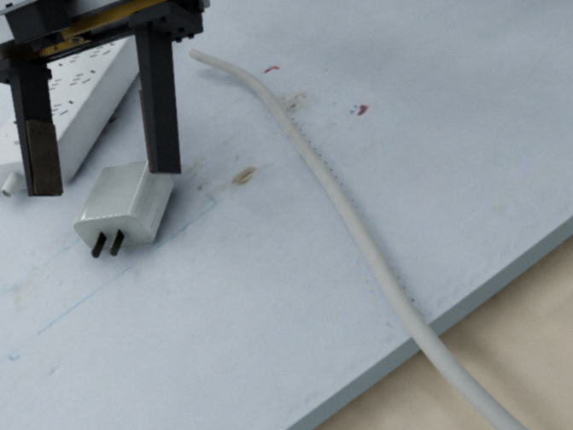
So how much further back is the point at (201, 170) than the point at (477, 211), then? I'd say 3.3 in.
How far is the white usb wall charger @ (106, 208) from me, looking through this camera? Maybe 11.9 in.
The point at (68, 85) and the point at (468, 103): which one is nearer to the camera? I'd say the point at (468, 103).
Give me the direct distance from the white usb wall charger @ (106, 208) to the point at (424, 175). About 6.7 in apart.
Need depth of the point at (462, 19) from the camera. Around 14.6 in.
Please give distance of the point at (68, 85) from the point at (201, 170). The distance is about 7.0 in.
